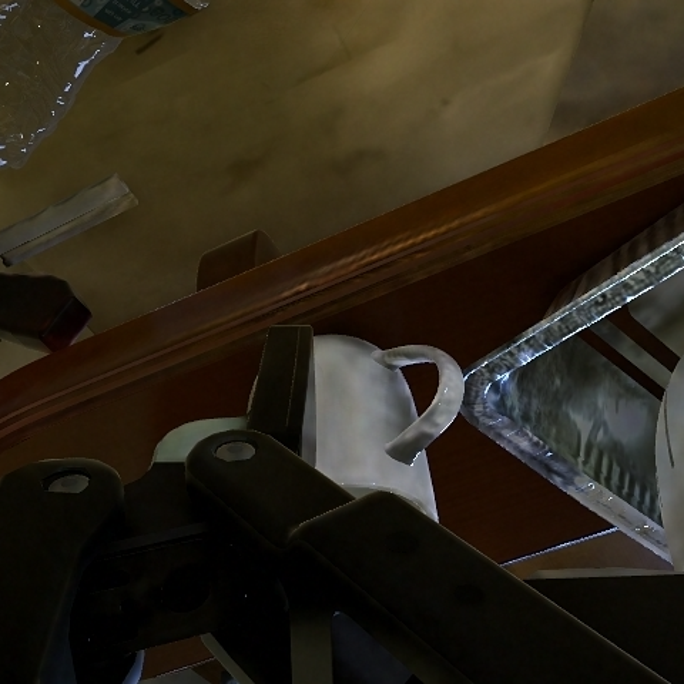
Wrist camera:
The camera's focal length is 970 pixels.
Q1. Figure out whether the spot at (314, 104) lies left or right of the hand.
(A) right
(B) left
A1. (B) left

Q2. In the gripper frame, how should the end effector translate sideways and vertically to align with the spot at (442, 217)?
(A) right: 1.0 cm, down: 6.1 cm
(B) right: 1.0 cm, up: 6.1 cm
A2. (A) right: 1.0 cm, down: 6.1 cm

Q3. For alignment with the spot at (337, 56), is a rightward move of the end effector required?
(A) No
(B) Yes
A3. (A) No

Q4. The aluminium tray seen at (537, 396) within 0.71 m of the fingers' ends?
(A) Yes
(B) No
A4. (A) Yes

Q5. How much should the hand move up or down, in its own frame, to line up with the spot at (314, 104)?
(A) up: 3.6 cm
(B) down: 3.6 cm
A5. (B) down: 3.6 cm

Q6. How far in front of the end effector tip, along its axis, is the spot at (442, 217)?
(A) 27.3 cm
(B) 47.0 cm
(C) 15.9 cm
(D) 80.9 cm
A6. (A) 27.3 cm

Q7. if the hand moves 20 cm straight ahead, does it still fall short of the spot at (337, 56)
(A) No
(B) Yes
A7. (B) Yes

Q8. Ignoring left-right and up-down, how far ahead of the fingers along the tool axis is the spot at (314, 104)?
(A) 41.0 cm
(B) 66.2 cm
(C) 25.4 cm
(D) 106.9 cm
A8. (A) 41.0 cm

